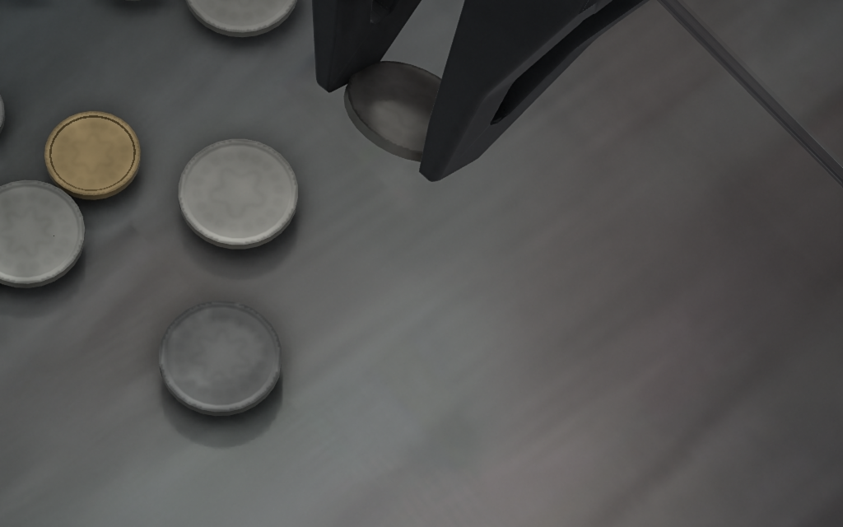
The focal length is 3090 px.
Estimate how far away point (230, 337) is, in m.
0.630
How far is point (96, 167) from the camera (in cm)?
64.5
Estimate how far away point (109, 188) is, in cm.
64.3
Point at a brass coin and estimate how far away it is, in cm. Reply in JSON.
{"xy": [114, 150], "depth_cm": 64.7}
